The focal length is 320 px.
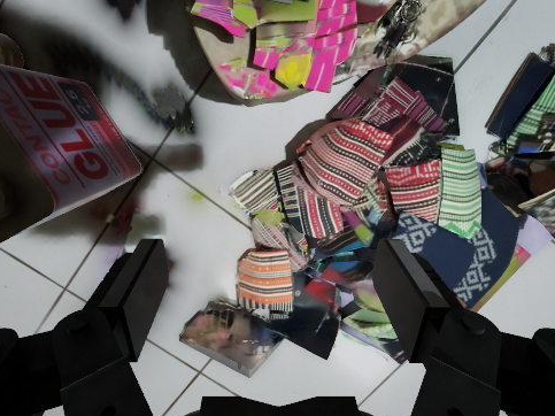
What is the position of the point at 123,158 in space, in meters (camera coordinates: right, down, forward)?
(-0.235, -0.076, 0.472)

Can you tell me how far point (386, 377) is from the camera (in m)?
0.66

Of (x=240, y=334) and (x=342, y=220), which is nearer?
(x=342, y=220)

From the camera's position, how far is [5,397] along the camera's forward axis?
7.1 cm

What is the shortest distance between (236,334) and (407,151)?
0.42 m

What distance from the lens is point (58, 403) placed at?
3.05 inches

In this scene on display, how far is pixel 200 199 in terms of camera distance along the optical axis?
545mm

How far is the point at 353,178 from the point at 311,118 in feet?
0.42

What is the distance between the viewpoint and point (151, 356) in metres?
0.62

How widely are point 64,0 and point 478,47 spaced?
0.63 m

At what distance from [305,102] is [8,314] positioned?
2.213ft

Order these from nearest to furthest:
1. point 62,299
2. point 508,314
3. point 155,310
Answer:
point 155,310 < point 62,299 < point 508,314

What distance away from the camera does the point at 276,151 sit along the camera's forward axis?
1.733 ft

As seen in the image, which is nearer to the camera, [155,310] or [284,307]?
[155,310]

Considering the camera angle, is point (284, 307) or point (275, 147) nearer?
point (275, 147)

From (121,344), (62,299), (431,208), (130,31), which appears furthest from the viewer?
(62,299)

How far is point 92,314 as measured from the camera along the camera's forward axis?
0.08m

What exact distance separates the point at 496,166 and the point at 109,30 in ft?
2.14

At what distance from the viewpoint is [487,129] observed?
53.1cm

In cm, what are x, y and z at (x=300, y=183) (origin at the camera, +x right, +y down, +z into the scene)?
(3.4, -3.8, 49.5)

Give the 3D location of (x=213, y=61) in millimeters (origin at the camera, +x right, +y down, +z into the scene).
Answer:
(-62, -140, 300)

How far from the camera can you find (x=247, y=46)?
298 millimetres

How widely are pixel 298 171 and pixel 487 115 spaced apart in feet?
1.05
